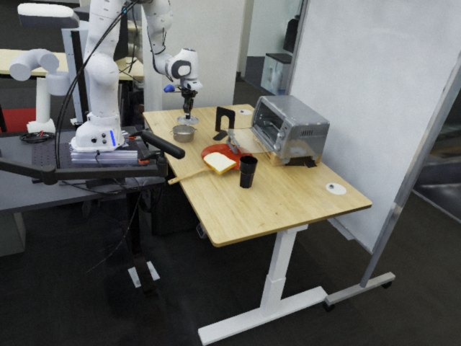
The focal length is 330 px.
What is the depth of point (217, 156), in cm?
154.9
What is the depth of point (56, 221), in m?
2.15
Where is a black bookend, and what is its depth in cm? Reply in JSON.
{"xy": [224, 111], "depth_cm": 181.8}
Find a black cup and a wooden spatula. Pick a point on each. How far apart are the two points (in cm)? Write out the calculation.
Black cup: at (245, 180), depth ≈ 141.4 cm
Wooden spatula: at (201, 170), depth ≈ 148.6 cm
Difference in the image plane ≈ 20.3 cm
Depth difference = 148.6 - 141.4 = 7.2 cm
Distance = sqrt(difference in the image plane^2 + depth difference^2) = sqrt(20.3^2 + 7.2^2) = 21.5 cm
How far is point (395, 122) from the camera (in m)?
1.52
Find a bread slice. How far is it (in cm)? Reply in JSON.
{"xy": [219, 161], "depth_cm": 151.7}
